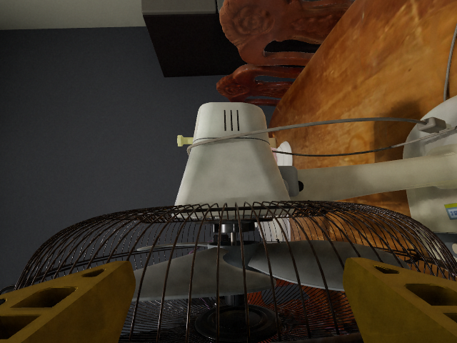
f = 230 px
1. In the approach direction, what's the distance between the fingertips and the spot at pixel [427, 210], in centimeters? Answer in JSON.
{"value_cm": 26.0}
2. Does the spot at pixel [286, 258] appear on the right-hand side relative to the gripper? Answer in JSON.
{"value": true}
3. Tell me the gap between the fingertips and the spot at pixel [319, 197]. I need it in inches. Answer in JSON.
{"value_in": 9.8}
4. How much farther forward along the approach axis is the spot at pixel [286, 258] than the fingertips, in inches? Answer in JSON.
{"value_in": 5.2}
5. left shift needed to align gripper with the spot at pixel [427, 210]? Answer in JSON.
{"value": false}
